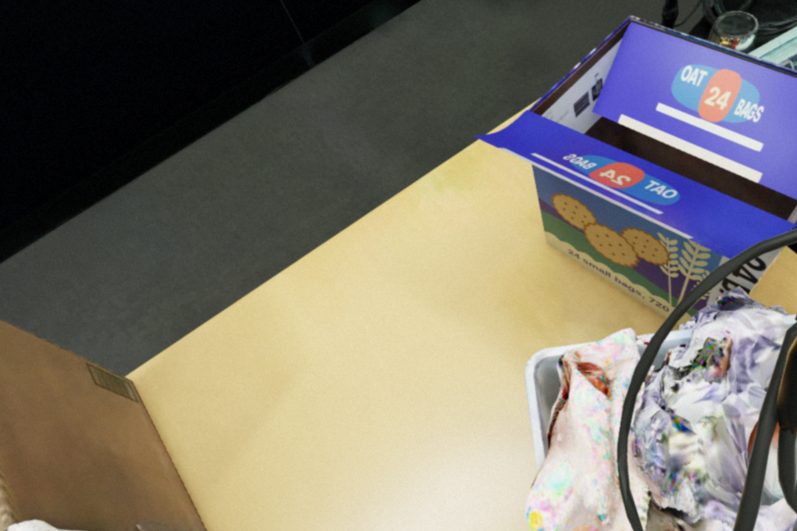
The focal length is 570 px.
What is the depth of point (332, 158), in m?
1.931
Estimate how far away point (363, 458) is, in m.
0.658
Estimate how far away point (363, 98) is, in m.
2.039
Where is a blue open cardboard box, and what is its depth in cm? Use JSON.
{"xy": [631, 175], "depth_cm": 47.7}
